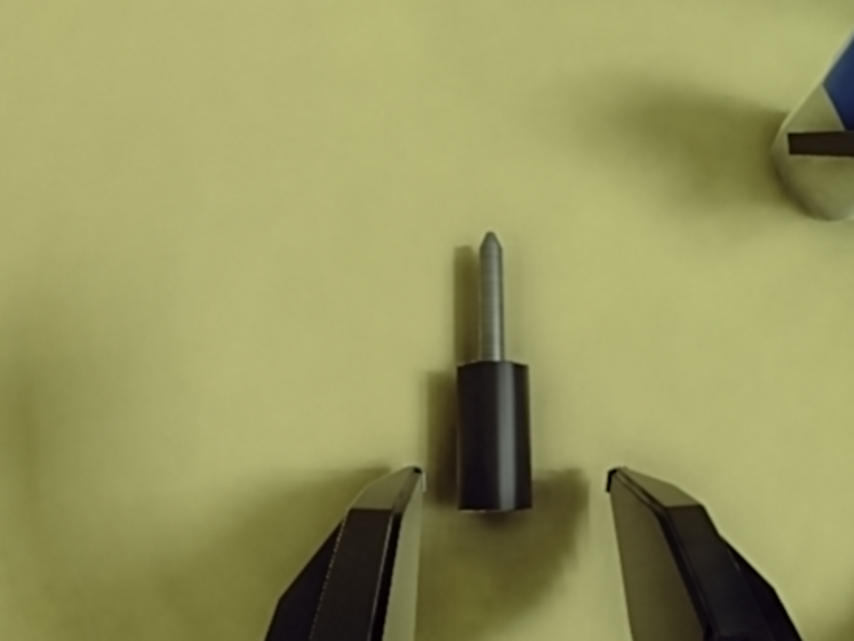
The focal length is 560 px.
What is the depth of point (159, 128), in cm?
13.1
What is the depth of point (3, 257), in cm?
12.5
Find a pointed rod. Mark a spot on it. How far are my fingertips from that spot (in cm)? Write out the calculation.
Where the fingertips would meet: pixel (525, 478), depth ≈ 10.6 cm
Pointed rod: pixel (503, 434), depth ≈ 10.1 cm
Forward = object depth - fingertip depth = 10.1 - 10.6 = -0.5 cm
Right of the fingertips ≈ -0.4 cm
Down from the fingertips ≈ -0.9 cm
Straight-line distance = √(forward² + right² + down²) = √((-0.5)² + (-0.4)² + (-0.9)²) = 1.1 cm
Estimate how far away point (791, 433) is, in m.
0.116
